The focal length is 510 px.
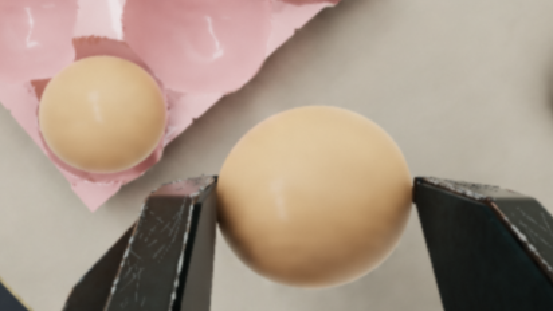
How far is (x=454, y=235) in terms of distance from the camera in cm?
8.8

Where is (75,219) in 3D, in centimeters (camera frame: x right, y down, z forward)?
(-7.9, 2.5, 19.9)

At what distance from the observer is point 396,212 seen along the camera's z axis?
101 mm

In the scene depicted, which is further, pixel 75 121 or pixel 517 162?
pixel 517 162

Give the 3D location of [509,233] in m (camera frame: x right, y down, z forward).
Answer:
(0.032, 0.011, 0.071)

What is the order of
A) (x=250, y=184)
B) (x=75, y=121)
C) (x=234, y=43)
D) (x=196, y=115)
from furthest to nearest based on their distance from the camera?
(x=234, y=43) → (x=196, y=115) → (x=75, y=121) → (x=250, y=184)

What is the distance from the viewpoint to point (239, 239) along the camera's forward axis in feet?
0.308

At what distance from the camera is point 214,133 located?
20.2cm

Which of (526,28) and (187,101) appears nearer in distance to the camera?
(187,101)

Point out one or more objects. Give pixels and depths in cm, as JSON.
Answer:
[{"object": "brown egg", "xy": [330, 195], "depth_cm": 9.1}]

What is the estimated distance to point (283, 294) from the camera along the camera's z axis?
0.660 feet

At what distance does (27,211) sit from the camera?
19.8cm

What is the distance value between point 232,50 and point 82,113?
2.76 inches

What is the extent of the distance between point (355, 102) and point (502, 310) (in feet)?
0.457

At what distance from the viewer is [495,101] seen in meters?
0.207

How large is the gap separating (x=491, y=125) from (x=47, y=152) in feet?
0.555

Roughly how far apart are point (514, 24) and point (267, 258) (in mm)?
166

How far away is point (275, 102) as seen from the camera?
0.203 meters
